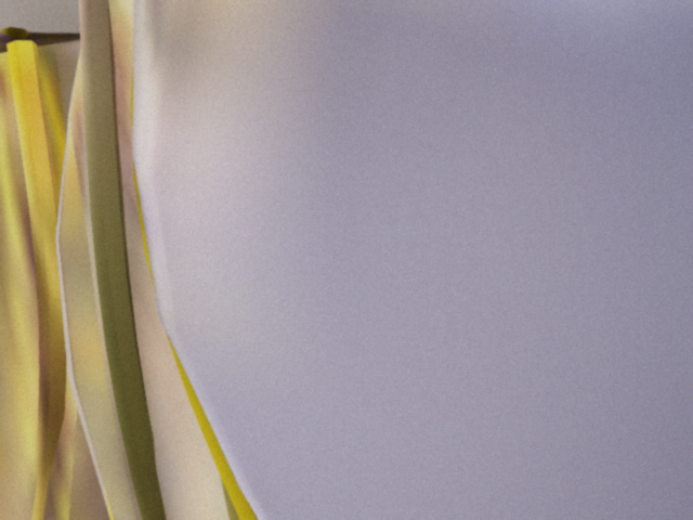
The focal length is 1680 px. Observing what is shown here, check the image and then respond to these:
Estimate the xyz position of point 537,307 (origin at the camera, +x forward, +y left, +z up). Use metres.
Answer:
(0.633, -0.072, -0.018)

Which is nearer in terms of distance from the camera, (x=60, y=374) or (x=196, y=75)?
(x=196, y=75)

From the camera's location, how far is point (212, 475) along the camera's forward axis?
603 mm

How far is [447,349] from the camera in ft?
2.007

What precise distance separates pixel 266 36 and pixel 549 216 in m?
0.134

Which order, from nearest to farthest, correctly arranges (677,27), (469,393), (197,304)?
(197,304)
(469,393)
(677,27)

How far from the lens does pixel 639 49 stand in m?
0.675

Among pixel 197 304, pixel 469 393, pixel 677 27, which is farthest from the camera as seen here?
pixel 677 27

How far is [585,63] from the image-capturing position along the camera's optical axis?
2.155 feet

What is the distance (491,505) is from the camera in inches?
24.04

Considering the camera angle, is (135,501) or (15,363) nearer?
(135,501)

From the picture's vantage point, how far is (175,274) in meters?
0.561

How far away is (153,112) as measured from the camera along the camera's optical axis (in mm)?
562

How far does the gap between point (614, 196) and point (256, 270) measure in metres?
0.161

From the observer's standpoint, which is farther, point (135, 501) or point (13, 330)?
point (13, 330)

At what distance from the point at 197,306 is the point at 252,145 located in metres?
0.060

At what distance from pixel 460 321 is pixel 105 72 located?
6.31 inches

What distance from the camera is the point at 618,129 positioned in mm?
663

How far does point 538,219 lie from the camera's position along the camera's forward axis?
636 mm

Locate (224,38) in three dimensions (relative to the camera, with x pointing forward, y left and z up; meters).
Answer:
(0.573, 0.042, 0.075)

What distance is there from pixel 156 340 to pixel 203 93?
0.101m

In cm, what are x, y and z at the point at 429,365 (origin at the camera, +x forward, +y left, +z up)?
(60.7, -3.0, -3.8)

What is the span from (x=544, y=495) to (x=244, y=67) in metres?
0.193
